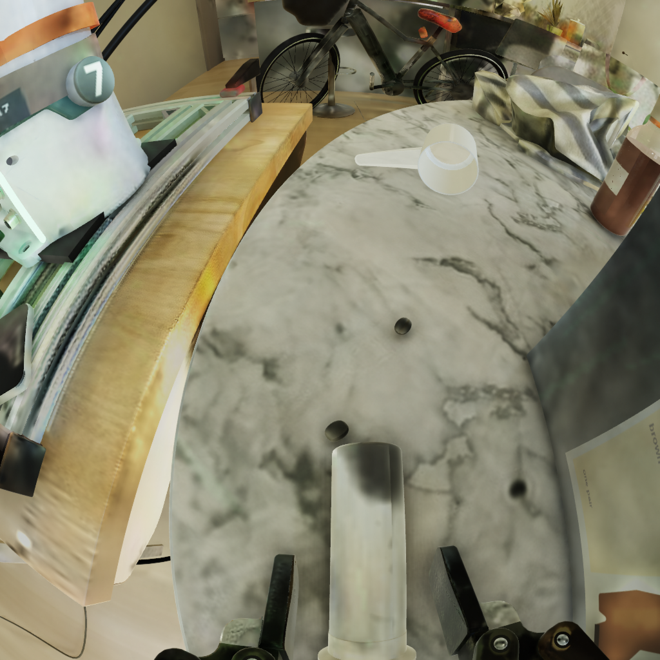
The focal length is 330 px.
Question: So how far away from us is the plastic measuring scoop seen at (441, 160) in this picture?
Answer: 25.4 centimeters

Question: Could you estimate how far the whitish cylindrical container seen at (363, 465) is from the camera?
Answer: 10.7 centimeters

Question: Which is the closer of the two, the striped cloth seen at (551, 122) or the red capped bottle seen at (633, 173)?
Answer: the red capped bottle

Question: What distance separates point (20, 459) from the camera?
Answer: 12.8 centimeters

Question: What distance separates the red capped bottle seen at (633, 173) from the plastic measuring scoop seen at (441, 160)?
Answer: 17.9 centimeters

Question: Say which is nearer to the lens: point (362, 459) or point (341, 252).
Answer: point (362, 459)

